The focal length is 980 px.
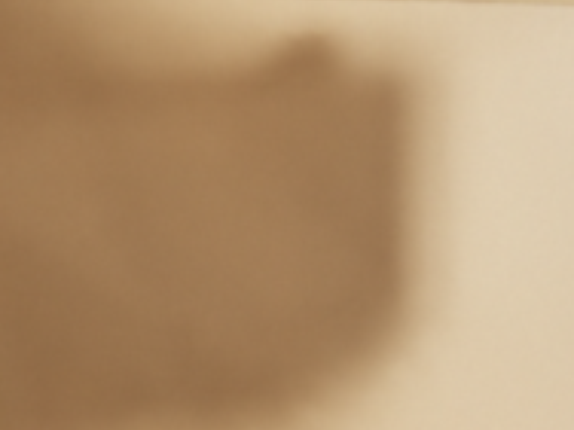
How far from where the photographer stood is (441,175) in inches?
6.28

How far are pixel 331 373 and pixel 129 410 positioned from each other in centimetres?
3.7

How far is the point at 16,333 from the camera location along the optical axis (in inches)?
6.87

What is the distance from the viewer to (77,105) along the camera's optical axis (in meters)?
0.160

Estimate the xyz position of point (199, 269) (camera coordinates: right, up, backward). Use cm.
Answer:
(-1.5, -0.9, -16.8)

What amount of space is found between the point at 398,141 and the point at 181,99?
0.035 metres

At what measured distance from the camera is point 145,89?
0.521 ft

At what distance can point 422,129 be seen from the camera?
15.8 cm

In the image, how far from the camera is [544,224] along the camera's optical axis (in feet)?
0.527

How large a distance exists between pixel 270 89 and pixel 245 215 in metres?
0.021

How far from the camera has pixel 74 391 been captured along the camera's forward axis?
17.7 centimetres

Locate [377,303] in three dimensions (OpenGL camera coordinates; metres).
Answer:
(0.014, -0.015, -0.167)

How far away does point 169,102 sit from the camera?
0.522 feet

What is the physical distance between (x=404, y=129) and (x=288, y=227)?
0.025 metres

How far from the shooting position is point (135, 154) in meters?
0.162

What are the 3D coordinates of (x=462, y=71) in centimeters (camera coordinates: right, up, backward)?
(2.6, 2.2, -15.4)
